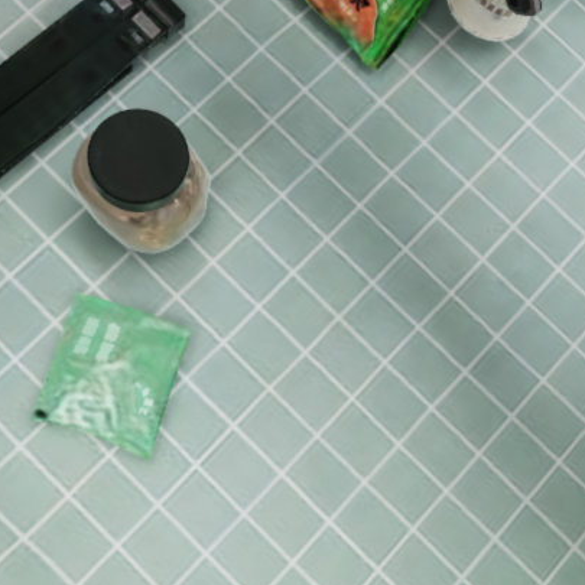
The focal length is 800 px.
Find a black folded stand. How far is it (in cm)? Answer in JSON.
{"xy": [41, 70], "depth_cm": 59.0}
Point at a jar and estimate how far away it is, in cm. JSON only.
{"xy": [149, 237], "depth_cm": 54.5}
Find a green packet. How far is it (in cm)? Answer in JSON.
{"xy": [123, 360], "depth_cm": 56.0}
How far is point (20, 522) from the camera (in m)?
0.54
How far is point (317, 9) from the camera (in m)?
0.63
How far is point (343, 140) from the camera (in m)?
0.62
